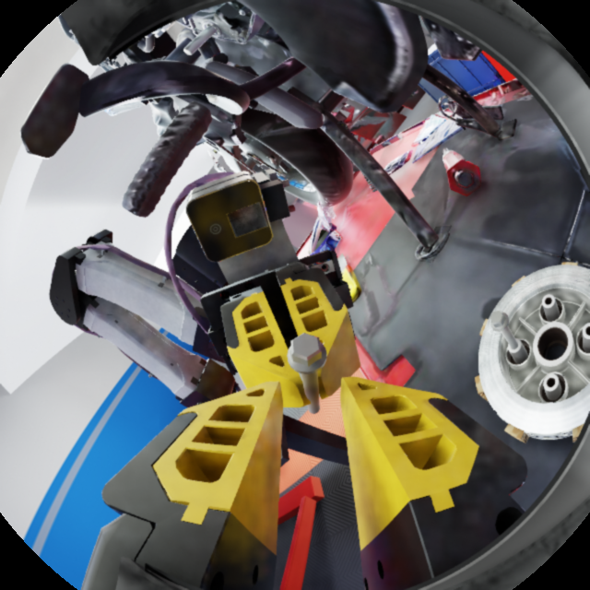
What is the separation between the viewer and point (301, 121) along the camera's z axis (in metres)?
0.210

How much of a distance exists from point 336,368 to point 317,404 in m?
0.017

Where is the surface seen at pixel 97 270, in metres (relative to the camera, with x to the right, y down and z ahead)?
(-0.231, -0.029, 0.231)

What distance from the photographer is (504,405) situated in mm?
100

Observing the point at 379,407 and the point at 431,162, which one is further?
the point at 431,162

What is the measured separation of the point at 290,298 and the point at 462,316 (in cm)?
17.4

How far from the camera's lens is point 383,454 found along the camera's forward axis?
0.137ft

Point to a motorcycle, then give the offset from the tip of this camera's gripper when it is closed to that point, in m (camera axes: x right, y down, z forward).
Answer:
(239, 98), offset (-0.033, -0.130, 0.001)

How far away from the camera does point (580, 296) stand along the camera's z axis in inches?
3.28

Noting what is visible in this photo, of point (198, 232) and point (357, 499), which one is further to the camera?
point (198, 232)

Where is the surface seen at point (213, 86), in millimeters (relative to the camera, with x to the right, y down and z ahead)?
(-34, -86, 76)

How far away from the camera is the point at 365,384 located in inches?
3.06

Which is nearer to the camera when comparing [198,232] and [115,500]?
[115,500]

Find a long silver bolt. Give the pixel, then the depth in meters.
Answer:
(310, 360), 0.066 meters

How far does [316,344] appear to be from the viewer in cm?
6.7

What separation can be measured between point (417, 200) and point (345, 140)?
0.198m

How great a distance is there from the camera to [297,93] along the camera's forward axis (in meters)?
0.249

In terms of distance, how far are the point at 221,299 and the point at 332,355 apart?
8.5 cm

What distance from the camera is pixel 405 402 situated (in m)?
0.065
